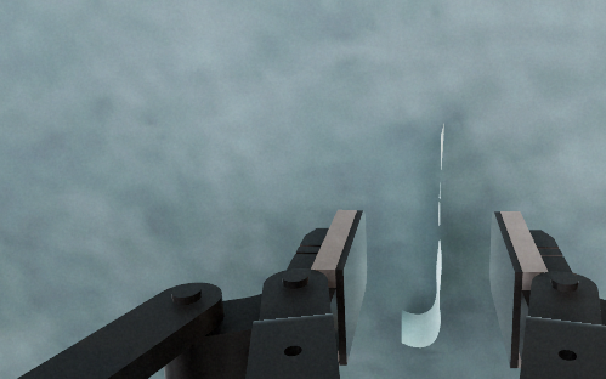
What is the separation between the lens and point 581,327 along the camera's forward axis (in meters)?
0.083

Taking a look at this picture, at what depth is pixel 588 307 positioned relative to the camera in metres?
0.097

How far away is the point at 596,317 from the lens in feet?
0.309

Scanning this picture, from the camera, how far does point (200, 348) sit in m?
0.111

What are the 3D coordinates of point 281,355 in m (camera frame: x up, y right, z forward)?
(-0.023, -0.002, 0.085)

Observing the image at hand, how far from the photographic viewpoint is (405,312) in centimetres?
19.6

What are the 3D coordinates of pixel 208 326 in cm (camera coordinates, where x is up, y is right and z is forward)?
(-2.4, -1.6, 11.0)

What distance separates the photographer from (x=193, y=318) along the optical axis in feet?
0.350

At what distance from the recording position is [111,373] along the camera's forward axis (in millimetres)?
94

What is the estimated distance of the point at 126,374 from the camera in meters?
0.096

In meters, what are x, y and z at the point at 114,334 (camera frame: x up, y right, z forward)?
(-0.023, -0.029, 0.104)

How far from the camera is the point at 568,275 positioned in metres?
0.106

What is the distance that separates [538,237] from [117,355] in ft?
0.307
